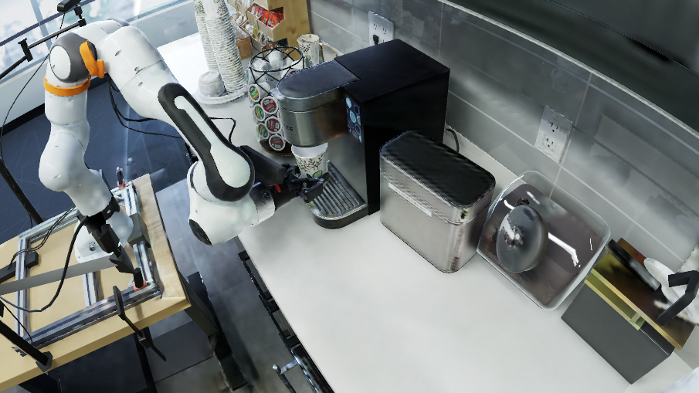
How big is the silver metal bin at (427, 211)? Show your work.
True span ≈ 24.8 cm
Edge pixels: (380, 168), (481, 231)
Span in pixels = sqrt((481 - 380)^2 + (231 - 168)^2) = 119 px
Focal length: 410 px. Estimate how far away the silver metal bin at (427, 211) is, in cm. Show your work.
Depth = focal length * true span / span in pixels = 410 * 24.8 / 119 = 85.4 cm
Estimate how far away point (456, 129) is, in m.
1.055
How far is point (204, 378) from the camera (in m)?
1.475
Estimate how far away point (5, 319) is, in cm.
84.2
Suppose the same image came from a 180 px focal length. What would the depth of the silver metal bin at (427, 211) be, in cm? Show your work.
Depth = focal length * true span / span in pixels = 180 * 24.8 / 119 = 37.5 cm
